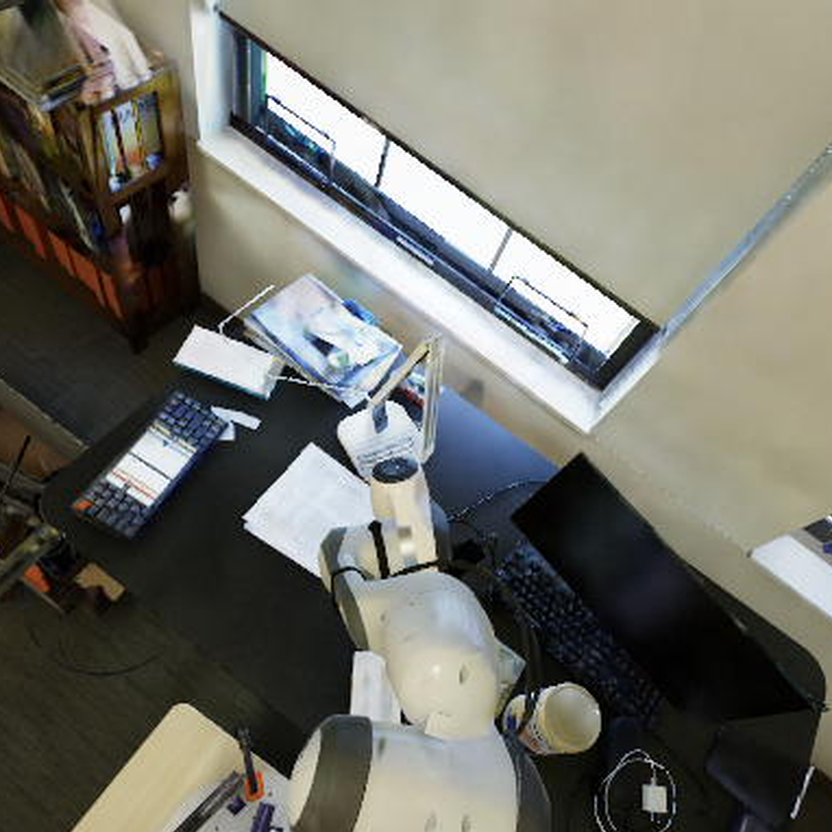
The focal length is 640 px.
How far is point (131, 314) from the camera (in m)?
2.035
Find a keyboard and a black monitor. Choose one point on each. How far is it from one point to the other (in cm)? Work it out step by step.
Keyboard: pixel (175, 410), depth ~ 133.0 cm
Black monitor: pixel (615, 589), depth ~ 120.6 cm
Gap across the image ~ 94.6 cm
Depth gap = 133.0 - 120.6 = 12.4 cm
Total distance = sqrt(gap across the image**2 + depth gap**2) = sqrt(94.6**2 + 12.4**2) = 95.4 cm
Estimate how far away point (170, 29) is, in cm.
149.4
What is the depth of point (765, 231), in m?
1.068
